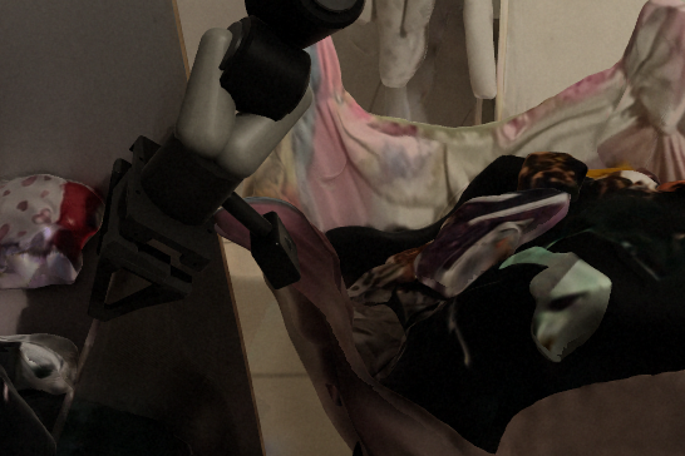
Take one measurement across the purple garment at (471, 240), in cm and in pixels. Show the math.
True span ≈ 19.9 cm
Edge pixels: (417, 279), (546, 187)
Span in pixels = √((546 - 417)² + (279 - 187)²) = 158 px
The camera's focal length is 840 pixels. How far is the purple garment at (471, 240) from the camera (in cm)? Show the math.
Depth = focal length × true span / span in pixels = 840 × 19.9 / 158 = 105.8 cm
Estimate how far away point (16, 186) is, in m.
0.801
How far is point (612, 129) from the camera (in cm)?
117.0
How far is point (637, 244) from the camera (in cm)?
96.1
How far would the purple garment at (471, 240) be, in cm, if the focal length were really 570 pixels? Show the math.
Depth = focal length × true span / span in pixels = 570 × 19.9 / 158 = 71.8 cm
